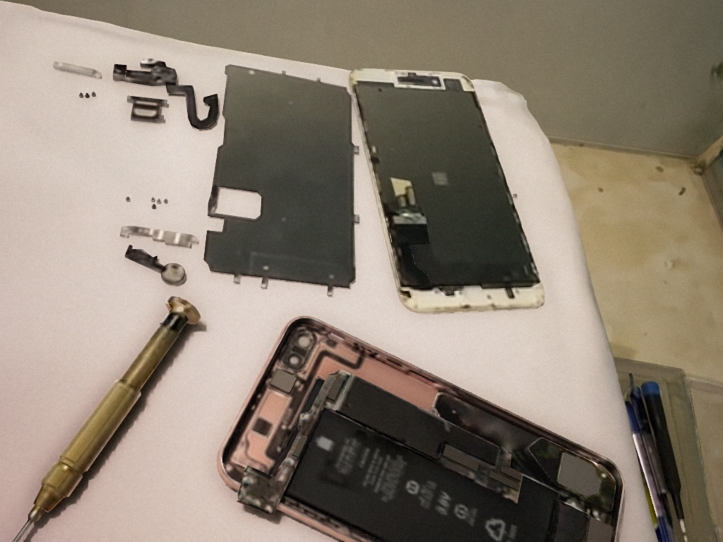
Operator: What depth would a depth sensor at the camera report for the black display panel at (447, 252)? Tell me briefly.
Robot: Looks like 14 in.
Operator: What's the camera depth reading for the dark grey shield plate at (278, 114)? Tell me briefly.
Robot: Maybe 14 in.
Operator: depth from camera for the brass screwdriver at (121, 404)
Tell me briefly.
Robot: Around 10 in.
